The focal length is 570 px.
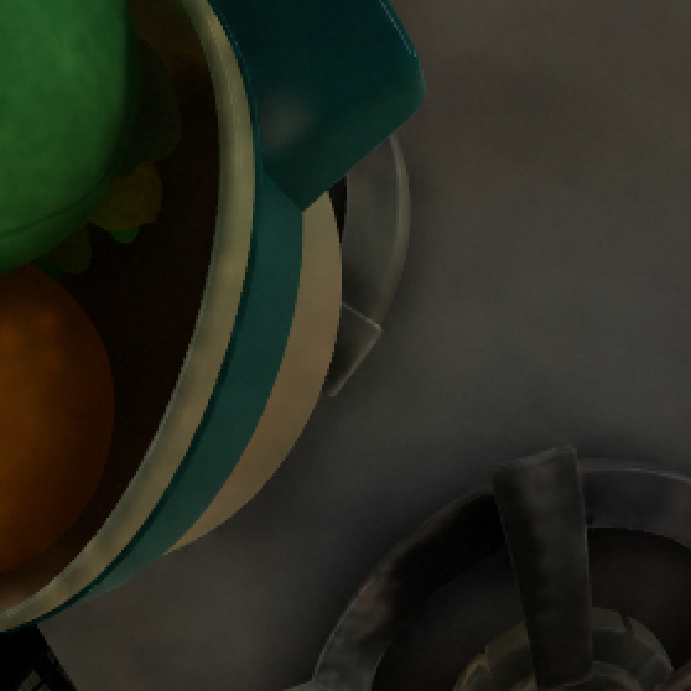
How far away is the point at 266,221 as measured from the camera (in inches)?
2.29

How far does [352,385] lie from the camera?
13.7 cm

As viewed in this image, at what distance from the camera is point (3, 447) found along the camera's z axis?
70 mm

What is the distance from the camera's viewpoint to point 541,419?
0.414ft

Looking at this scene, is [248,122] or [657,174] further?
[657,174]

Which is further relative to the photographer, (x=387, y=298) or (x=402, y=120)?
(x=387, y=298)

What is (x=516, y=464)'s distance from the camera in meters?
0.10

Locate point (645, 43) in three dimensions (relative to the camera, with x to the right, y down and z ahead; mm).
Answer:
(87, -80, 127)

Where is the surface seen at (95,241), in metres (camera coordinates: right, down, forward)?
(-0.059, -0.026, 0.125)

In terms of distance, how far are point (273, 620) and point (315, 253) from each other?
99 mm

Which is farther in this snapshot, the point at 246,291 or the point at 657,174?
the point at 657,174

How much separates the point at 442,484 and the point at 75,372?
0.281 ft

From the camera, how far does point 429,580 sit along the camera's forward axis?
0.382 feet

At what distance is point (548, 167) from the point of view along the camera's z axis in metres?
0.13

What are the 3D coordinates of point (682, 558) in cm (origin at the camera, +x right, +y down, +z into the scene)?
(8.4, 4.7, 11.4)

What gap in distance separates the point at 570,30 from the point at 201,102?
10.1 centimetres

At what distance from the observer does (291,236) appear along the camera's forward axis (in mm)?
66

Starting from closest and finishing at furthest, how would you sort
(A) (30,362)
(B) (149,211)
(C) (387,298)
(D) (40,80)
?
(D) (40,80) < (A) (30,362) < (B) (149,211) < (C) (387,298)

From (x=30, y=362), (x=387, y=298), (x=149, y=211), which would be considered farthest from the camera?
(x=387, y=298)

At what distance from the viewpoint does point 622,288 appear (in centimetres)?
12.5

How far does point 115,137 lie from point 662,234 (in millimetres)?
122

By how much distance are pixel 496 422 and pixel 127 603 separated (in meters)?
0.11

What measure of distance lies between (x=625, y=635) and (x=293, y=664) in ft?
0.28
